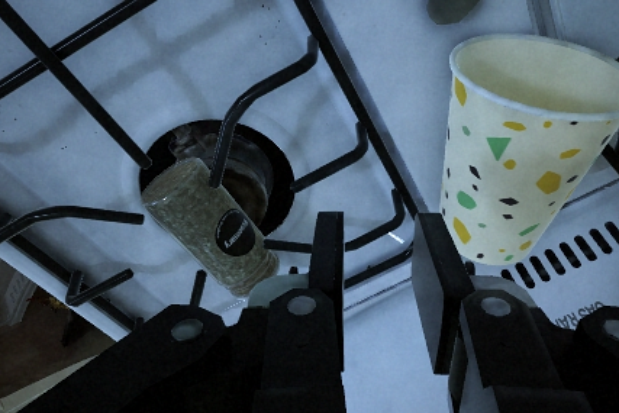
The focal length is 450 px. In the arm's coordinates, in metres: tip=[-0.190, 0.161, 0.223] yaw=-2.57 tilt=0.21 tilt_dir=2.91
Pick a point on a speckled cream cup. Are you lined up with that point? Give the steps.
Speckled cream cup: at (521, 167)
Spot straight below the gripper: (315, 58)
Error right in the picture ≈ 0.087 m
Error up in the picture ≈ -0.027 m
Picture right, in the arm's axes = (cos(yaw), sin(yaw)) = (cos(-2.57), sin(-2.57)) = (-0.841, -0.541)
Picture up, in the arm's axes = (-sin(yaw), cos(yaw)) = (0.541, -0.841)
Move = error right · picture right + error up · picture up = 0.087 · (-0.841, -0.541) + (-0.027) · (0.541, -0.841) = (-0.088, -0.024) m
Target = tip + move = (-0.190, 0.161) + (-0.088, -0.024) = (-0.278, 0.137) m
Distance to move = √((-0.088)² + (-0.024)²) = 0.091 m
Lined up (within 0.02 m)? 0.091 ≥ 0.02, so no
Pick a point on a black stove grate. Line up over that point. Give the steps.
Black stove grate: at (225, 139)
Spot straight below the gripper: (315, 58)
Error right in the picture ≈ -0.053 m
Error up in the picture ≈ -0.025 m
Picture right, in the arm's axes = (cos(yaw), sin(yaw)) = (cos(-2.57), sin(-2.57)) = (-0.841, -0.541)
Picture up, in the arm's axes = (-sin(yaw), cos(yaw)) = (0.541, -0.841)
Move = error right · picture right + error up · picture up = -0.053 · (-0.841, -0.541) + (-0.025) · (0.541, -0.841) = (0.031, 0.050) m
Target = tip + move = (-0.190, 0.161) + (0.031, 0.050) = (-0.159, 0.211) m
Distance to move = √(0.031² + 0.050²) = 0.059 m
Lined up before the move (within 0.02 m)? 0.059 ≥ 0.02, so no
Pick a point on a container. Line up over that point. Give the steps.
Container: at (226, 245)
Spot straight below the gripper: (315, 58)
Error right in the picture ≈ -0.061 m
Error up in the picture ≈ -0.090 m
Picture right, in the arm's axes = (cos(yaw), sin(yaw)) = (cos(-2.57), sin(-2.57)) = (-0.841, -0.541)
Picture up, in the arm's axes = (-sin(yaw), cos(yaw)) = (0.541, -0.841)
Move = error right · picture right + error up · picture up = -0.061 · (-0.841, -0.541) + (-0.090) · (0.541, -0.841) = (0.003, 0.109) m
Target = tip + move = (-0.190, 0.161) + (0.003, 0.109) = (-0.187, 0.270) m
Distance to move = √(0.003² + 0.109²) = 0.109 m
Lined up before the move (within 0.02 m)? 0.109 ≥ 0.02, so no
